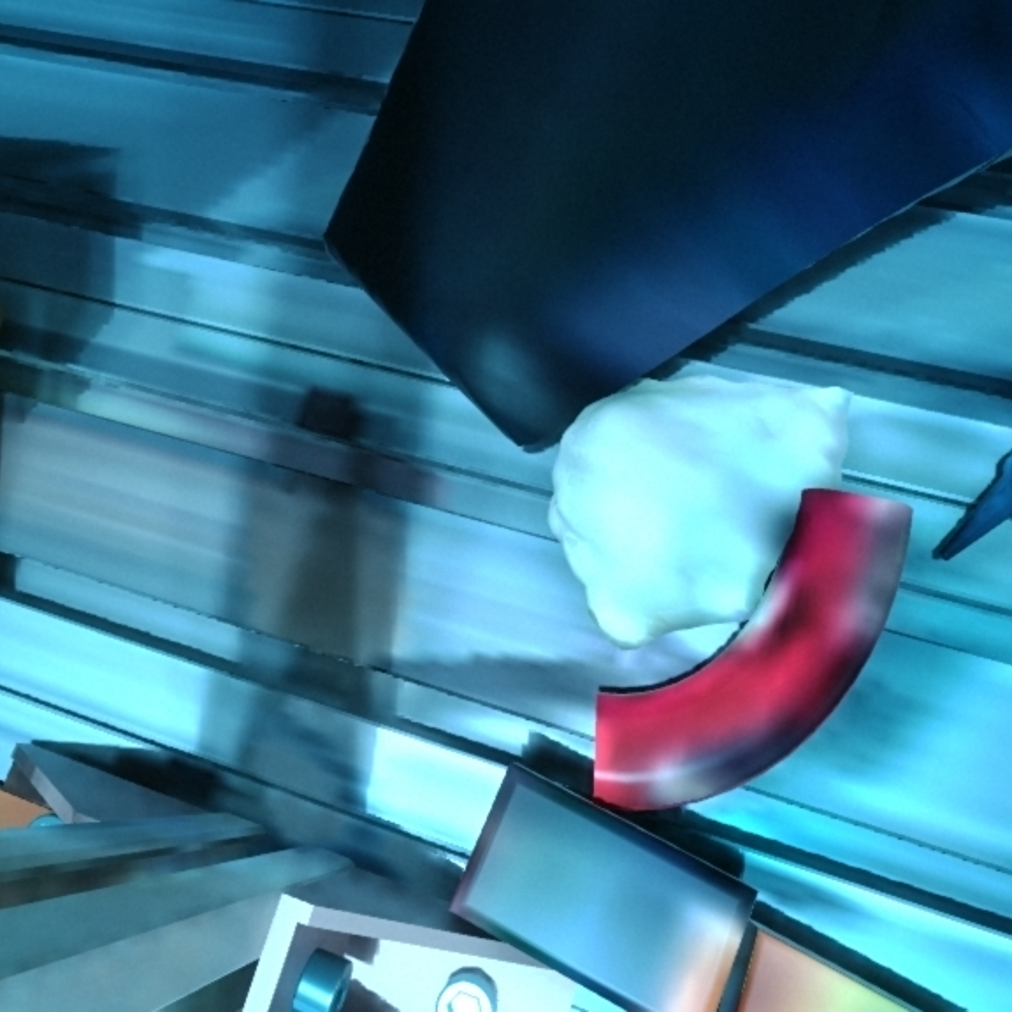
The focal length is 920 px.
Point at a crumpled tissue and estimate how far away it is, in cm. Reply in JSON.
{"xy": [654, 510], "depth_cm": 16.1}
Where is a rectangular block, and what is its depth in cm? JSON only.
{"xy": [687, 930], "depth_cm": 14.3}
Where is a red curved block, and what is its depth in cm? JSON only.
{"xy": [814, 624], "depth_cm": 15.9}
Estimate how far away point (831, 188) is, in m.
0.155
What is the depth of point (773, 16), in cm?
15.0
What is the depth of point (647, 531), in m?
0.162
